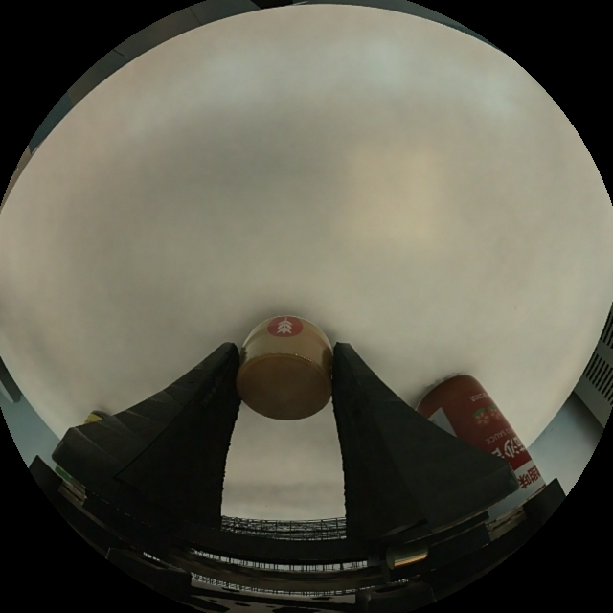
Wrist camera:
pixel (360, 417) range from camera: 4.3cm
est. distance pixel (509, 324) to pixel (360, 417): 12.5cm
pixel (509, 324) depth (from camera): 9.6cm
